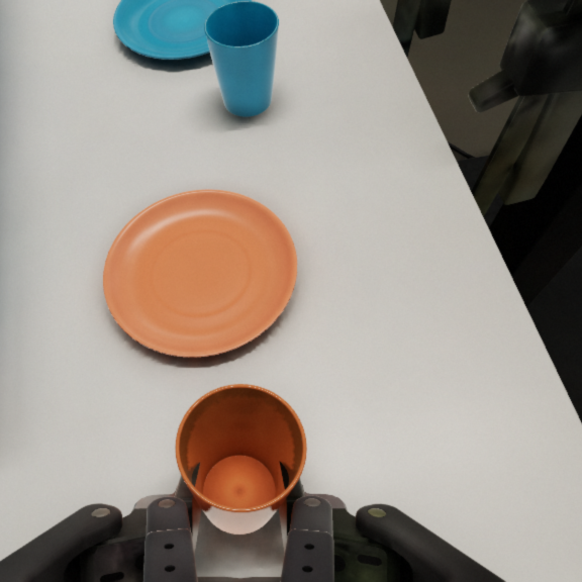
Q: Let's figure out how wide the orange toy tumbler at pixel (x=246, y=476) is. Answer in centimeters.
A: 4.1
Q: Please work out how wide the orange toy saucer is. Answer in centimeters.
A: 9.8
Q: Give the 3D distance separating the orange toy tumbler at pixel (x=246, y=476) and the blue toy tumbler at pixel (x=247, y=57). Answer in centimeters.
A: 21.3
